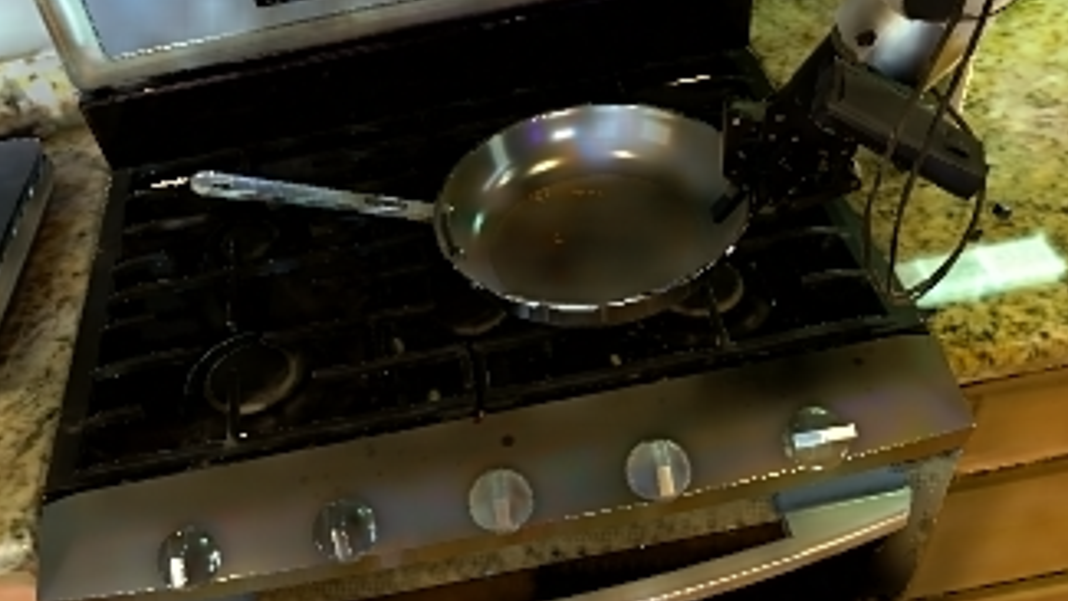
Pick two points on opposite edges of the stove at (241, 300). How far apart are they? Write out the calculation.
Actual size ≈ 35.3 cm
Edges: (76, 332), (433, 265)
Apparent size = sqrt((433 - 76)^2 + (332 - 265)^2) = 363 px
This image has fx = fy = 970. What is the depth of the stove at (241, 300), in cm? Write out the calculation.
Distance from the camera = focal length * actual size / apparent size = 970 * 35.3 / 363 = 94.3 cm
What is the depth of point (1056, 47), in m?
1.045
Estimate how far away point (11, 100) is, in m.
1.185
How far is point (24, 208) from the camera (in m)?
1.019
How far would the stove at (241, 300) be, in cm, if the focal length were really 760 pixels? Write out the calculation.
Distance from the camera = focal length * actual size / apparent size = 760 * 35.3 / 363 = 73.9 cm
